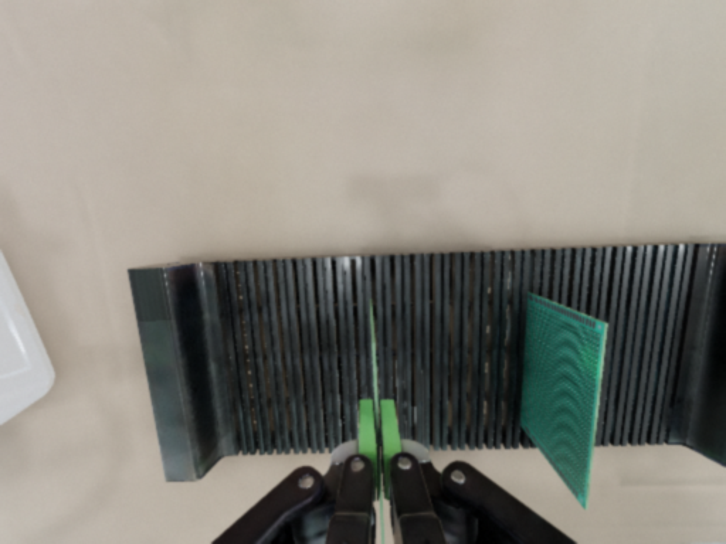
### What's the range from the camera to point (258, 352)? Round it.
It's roughly 9 inches from the lens.

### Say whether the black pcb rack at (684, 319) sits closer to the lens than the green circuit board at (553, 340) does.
nope

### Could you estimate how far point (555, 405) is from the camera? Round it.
Approximately 7 inches.

